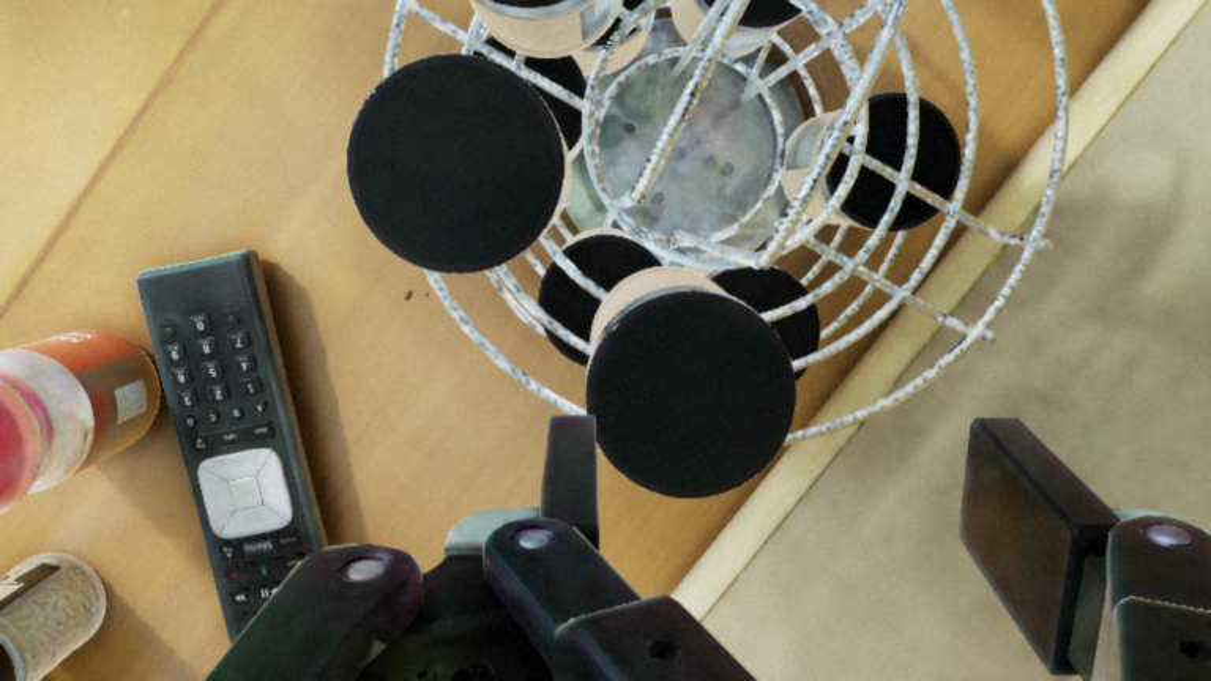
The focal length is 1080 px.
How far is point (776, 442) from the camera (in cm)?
22.8
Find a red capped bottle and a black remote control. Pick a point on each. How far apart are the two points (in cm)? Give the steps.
Red capped bottle: pixel (67, 379), depth ≈ 39.3 cm
Black remote control: pixel (246, 418), depth ≈ 43.9 cm
Gap across the image ≈ 5.3 cm
Depth gap = 43.9 − 39.3 = 4.6 cm
Straight-line distance = √(gap across the image² + depth gap²) = √(5.3² + 4.6²) = 7.0 cm
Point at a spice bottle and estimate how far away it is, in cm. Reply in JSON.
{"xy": [35, 618], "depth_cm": 42.3}
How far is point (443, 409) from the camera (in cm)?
46.6
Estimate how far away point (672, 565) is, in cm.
47.6
